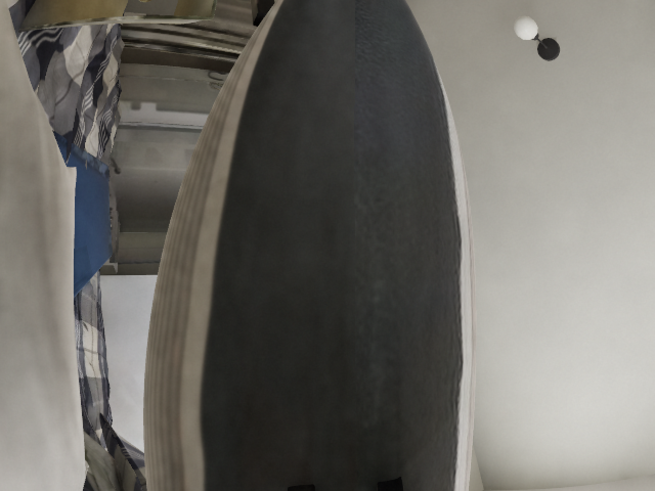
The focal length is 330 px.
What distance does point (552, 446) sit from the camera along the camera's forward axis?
113.5 cm

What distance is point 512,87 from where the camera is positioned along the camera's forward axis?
1380mm

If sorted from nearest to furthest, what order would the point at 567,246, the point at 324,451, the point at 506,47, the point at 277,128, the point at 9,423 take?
the point at 324,451 < the point at 277,128 < the point at 9,423 < the point at 567,246 < the point at 506,47

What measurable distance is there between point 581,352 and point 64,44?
1.986 metres

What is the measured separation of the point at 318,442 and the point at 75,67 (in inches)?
34.81

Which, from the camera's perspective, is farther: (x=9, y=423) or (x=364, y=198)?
(x=9, y=423)

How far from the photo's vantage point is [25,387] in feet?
0.500

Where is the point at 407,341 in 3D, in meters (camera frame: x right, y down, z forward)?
(0.022, 0.027, 0.088)

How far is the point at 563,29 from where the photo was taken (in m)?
1.056

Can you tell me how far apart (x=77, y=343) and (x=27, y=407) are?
689 millimetres

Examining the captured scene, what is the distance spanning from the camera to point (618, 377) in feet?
3.012

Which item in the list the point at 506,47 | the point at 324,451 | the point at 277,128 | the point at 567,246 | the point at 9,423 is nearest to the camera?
the point at 324,451

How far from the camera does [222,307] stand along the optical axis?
3.29 inches

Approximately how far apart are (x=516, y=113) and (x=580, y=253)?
74.6cm

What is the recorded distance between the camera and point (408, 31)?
125 millimetres

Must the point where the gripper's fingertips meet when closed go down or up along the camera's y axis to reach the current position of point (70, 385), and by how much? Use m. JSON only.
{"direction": "down", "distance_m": 0.077}

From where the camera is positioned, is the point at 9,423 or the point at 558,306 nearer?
the point at 9,423

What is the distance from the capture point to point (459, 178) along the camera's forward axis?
0.121 metres

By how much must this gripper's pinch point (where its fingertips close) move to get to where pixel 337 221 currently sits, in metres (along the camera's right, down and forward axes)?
(-0.002, -0.074, 0.001)

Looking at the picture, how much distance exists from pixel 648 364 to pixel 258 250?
5.024 ft

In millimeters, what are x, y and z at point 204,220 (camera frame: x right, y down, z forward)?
(-35, -7, 91)

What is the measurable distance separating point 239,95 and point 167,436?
0.107 meters

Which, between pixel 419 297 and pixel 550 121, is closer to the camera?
pixel 419 297

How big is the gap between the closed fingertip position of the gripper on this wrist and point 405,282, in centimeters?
5.9

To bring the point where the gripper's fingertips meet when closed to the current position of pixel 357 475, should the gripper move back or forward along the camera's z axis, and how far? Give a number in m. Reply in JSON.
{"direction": "back", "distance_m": 0.019}

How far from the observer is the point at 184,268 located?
0.288ft

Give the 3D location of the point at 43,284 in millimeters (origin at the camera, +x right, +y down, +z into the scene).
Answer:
(-247, 34, 215)
